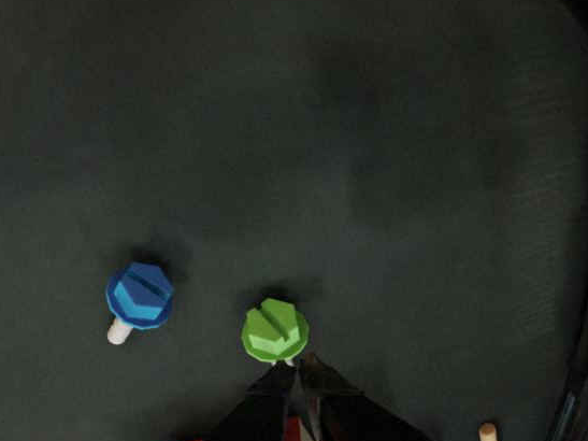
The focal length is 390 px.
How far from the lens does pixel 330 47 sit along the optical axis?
15.6 cm

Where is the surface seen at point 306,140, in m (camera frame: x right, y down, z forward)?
(0.006, -0.036, 0.172)

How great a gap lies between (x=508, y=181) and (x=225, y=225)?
0.482 feet

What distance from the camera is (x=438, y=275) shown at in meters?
0.207

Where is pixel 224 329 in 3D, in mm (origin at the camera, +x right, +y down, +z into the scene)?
(-39, 61, 212)

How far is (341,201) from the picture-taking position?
18.6cm

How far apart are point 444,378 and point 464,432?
0.289 ft

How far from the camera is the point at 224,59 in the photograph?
6.09 inches

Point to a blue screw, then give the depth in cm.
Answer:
[143, 294], 16.7 cm

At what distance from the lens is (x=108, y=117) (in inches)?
6.27

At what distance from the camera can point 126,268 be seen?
0.183m

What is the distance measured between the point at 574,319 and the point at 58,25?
355 millimetres

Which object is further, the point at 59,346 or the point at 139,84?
the point at 59,346

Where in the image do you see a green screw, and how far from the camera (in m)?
(260,338), 0.178 m

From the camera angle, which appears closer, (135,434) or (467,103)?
(467,103)

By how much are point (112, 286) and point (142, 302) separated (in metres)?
0.021

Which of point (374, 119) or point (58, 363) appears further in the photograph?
point (58, 363)

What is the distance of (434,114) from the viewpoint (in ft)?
0.559

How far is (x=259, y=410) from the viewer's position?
3.87 inches
